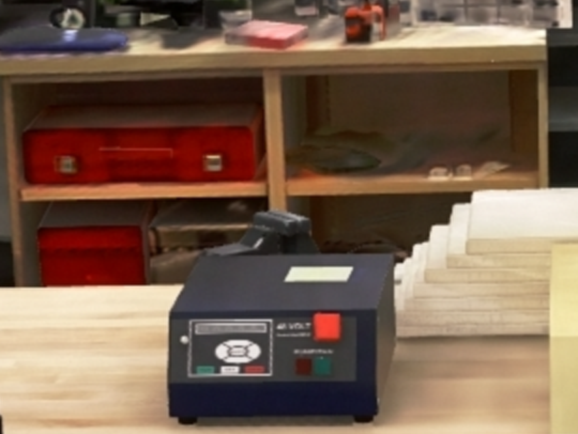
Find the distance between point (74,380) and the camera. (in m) 4.05 metres
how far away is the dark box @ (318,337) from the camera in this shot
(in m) 3.78 metres
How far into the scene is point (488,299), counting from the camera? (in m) 4.17 metres
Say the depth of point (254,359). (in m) 3.80 metres
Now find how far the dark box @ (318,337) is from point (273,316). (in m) 0.07 metres
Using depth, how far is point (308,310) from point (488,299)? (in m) 0.44 metres
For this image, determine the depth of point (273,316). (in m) 3.81 metres
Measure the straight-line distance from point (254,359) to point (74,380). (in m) 0.37 metres
